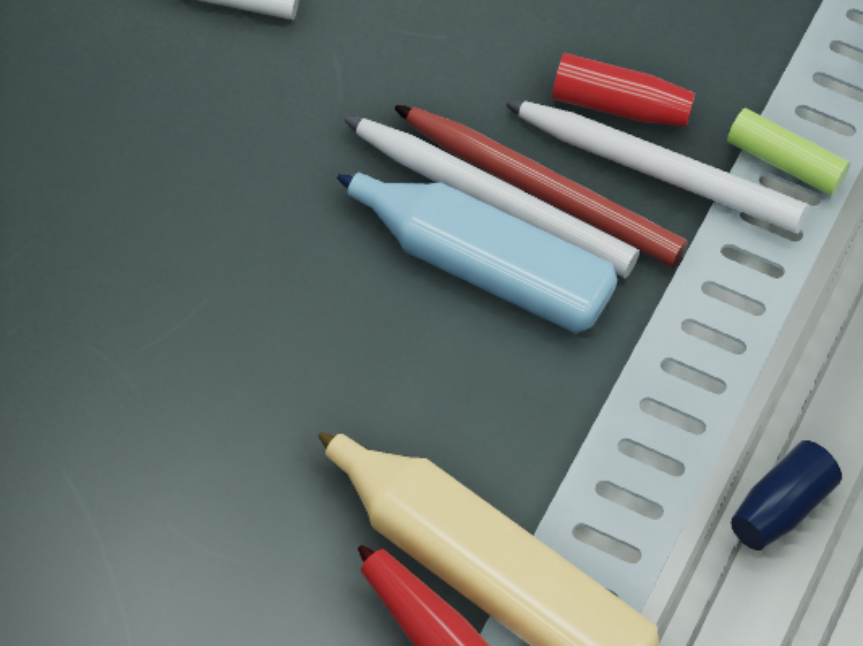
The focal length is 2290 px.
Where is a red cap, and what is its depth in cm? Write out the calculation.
Pixel: (632, 104)
Endpoints: (557, 75), (691, 109)
Apparent size = √((691 - 557)² + (109 - 75)²) = 138 px
Physical size ≈ 4.0 cm
Depth = focal length · physical size / apparent size = 2290 · 4.0 / 138 = 66.4 cm
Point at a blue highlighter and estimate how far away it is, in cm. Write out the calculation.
Pixel: (502, 263)
Endpoints: (336, 176), (606, 304)
Apparent size = √((606 - 336)² + (304 - 176)²) = 299 px
Physical size ≈ 8.4 cm
Depth = focal length · physical size / apparent size = 2290 · 8.4 / 299 = 64.3 cm
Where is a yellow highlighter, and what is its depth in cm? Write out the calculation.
Pixel: (465, 554)
Endpoints: (453, 587), (505, 516)
Apparent size = √((505 - 453)² + (587 - 516)²) = 88 px
Physical size ≈ 2.2 cm
Depth = focal length · physical size / apparent size = 2290 · 2.2 / 88 = 57.2 cm
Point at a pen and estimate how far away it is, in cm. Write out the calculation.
Pixel: (645, 154)
Endpoints: (506, 102), (805, 220)
Apparent size = √((805 - 506)² + (220 - 102)²) = 321 px
Physical size ≈ 9.4 cm
Depth = focal length · physical size / apparent size = 2290 · 9.4 / 321 = 67.1 cm
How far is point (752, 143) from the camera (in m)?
0.650
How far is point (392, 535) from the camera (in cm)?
56.9
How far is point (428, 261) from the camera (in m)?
0.627
